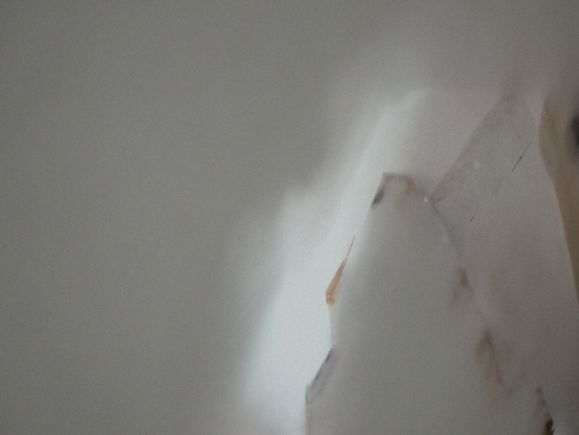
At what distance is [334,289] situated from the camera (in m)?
2.662

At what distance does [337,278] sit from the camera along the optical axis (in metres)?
2.669

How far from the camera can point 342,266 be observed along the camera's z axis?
105.29 inches

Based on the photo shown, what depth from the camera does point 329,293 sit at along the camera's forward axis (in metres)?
2.665

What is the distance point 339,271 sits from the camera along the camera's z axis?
8.773ft

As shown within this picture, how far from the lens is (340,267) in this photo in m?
2.677

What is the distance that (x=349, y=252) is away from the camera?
8.797 feet
